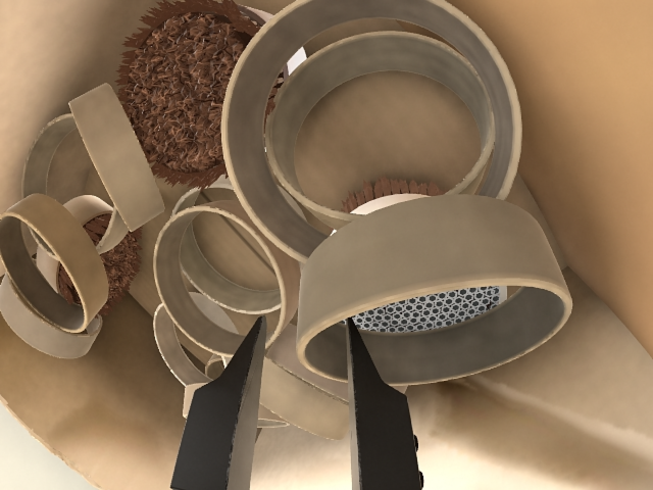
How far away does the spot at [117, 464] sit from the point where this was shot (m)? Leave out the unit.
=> 0.175
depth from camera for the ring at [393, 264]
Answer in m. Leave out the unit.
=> 0.065
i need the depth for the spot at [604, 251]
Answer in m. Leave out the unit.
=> 0.091
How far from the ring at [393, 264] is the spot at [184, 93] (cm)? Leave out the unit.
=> 11.6
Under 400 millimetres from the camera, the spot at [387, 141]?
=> Yep
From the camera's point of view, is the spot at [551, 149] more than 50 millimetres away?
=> Yep
